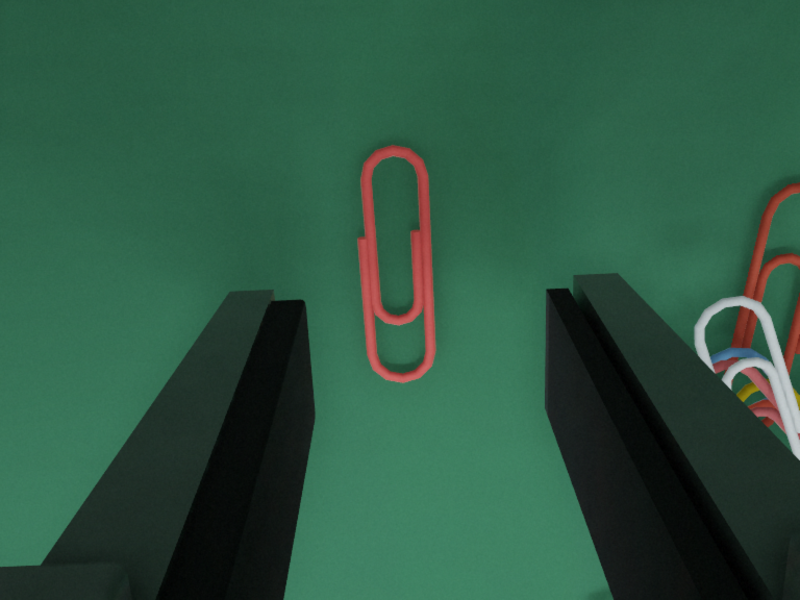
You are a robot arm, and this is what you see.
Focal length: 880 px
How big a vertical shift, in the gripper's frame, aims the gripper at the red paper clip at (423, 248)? Move 5 mm up.
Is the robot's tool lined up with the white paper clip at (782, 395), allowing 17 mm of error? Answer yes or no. no
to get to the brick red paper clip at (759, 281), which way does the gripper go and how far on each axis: To get to the brick red paper clip at (759, 281): 38 mm right, 1 mm up and 17 mm forward.
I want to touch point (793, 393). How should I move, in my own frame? About 39 mm right, 8 mm down and 8 mm forward.
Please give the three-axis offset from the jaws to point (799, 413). You'd move 40 mm right, 11 mm down and 8 mm forward.
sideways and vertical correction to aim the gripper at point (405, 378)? Shift 2 mm left and 10 mm down.
